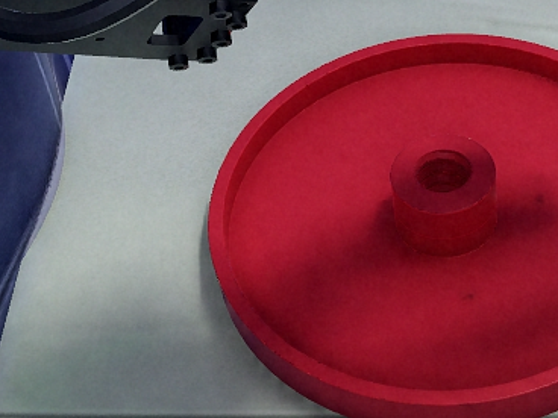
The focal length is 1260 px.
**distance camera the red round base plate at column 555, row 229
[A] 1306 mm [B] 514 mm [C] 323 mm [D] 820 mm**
B

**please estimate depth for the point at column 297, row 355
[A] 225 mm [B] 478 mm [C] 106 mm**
B

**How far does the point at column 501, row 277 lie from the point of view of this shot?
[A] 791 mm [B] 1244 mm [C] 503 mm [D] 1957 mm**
C

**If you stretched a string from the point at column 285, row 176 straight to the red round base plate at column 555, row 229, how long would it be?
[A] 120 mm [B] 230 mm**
A

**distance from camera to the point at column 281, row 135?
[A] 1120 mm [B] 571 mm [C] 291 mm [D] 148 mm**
B

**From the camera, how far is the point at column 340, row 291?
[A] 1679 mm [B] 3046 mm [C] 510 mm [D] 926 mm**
C

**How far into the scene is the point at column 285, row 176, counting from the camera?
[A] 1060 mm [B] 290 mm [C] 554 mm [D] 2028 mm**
C

